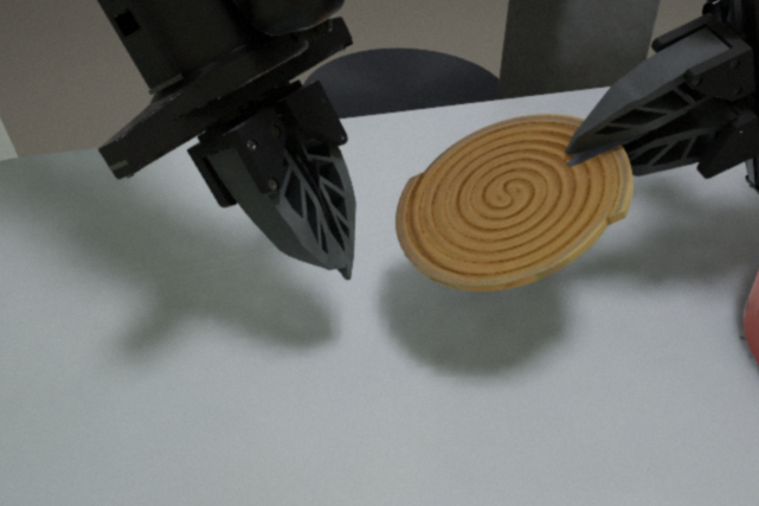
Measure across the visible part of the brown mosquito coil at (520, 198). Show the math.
Real span ≈ 12.0 cm
Opposite edges: (406, 256), (622, 148)
Span in pixels = √((622 - 406)² + (256 - 148)²) = 241 px
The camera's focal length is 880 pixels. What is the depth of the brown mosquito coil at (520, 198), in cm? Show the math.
Depth = focal length · real span / span in pixels = 880 · 12.0 / 241 = 43.8 cm
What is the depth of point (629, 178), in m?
0.421
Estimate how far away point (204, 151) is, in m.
0.396
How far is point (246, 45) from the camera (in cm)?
36.9
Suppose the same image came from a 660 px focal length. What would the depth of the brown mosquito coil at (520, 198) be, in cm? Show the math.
Depth = focal length · real span / span in pixels = 660 · 12.0 / 241 = 32.9 cm
